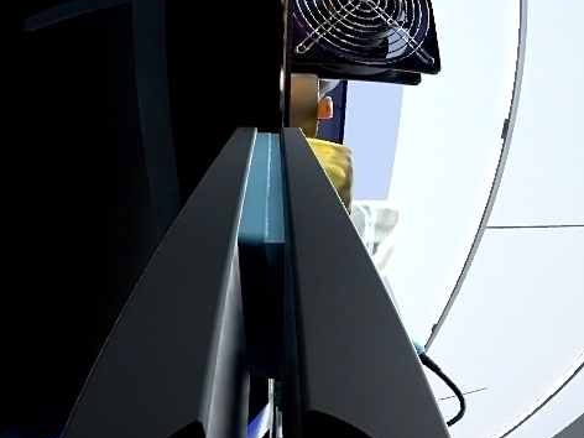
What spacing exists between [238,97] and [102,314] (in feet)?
4.360

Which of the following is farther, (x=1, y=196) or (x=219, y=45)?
(x=1, y=196)

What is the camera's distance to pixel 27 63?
548 mm

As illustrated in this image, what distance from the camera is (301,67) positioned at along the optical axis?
307 millimetres

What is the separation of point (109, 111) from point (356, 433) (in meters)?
1.384

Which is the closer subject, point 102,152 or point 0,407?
point 0,407

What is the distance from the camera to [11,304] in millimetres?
558

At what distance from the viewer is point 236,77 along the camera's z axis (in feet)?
0.224

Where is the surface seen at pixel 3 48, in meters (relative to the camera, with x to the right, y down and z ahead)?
(-0.751, -0.439, 0.436)

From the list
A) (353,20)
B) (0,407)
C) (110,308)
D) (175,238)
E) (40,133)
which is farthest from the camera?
(110,308)

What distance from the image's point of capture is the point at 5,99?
0.497 metres

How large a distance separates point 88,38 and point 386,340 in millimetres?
1296

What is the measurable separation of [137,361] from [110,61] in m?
1.416

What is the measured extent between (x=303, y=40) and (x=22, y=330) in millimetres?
993

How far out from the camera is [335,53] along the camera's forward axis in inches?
10.11

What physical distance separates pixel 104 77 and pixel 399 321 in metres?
1.368

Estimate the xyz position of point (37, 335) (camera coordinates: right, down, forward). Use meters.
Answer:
(-0.775, 0.374, 0.651)

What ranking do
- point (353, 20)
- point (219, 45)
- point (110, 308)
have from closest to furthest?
point (219, 45) → point (353, 20) → point (110, 308)

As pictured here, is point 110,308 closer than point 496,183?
Yes

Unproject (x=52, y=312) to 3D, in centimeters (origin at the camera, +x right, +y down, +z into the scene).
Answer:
(-77.7, 31.8, 74.1)

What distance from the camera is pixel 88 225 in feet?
3.219

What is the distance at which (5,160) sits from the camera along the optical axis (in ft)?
1.762

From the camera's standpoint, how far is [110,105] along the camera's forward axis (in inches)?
42.09
